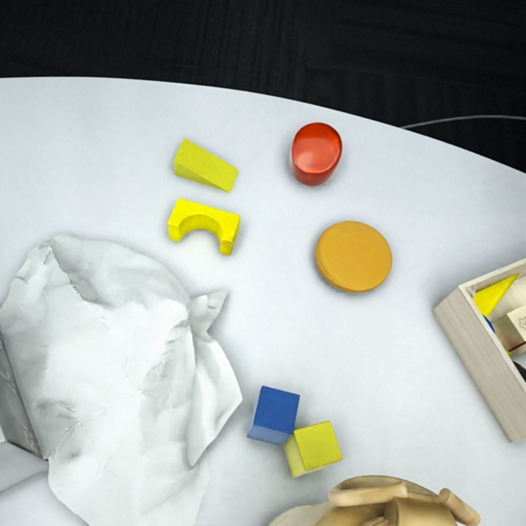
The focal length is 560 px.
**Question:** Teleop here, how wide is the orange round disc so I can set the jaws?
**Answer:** About 7.2 cm, judging by the image.

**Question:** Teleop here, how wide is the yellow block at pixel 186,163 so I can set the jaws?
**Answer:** About 3.2 cm, judging by the image.

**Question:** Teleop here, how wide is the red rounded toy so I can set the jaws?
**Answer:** About 4.8 cm, judging by the image.

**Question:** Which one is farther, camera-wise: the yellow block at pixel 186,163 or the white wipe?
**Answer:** The yellow block is the farther one.

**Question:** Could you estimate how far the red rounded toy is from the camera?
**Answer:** Close to 53.8 cm.

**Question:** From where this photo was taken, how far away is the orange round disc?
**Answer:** About 51.6 cm.

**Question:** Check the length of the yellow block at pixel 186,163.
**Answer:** That's around 6.4 cm.

